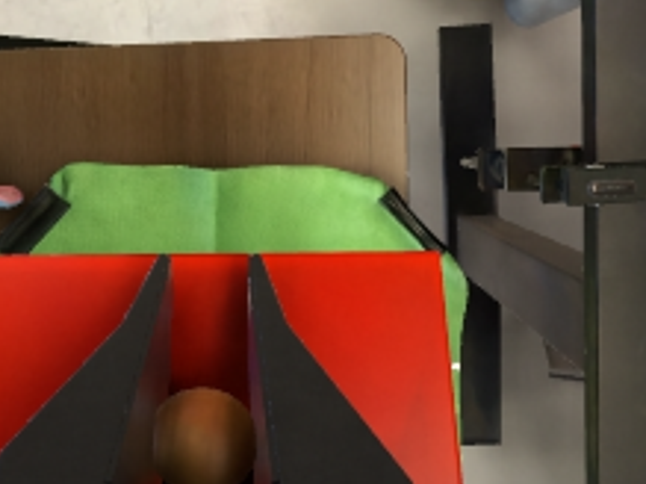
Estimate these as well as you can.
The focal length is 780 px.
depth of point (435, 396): 18.8 cm
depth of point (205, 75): 45.1 cm
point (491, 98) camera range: 112.5 cm
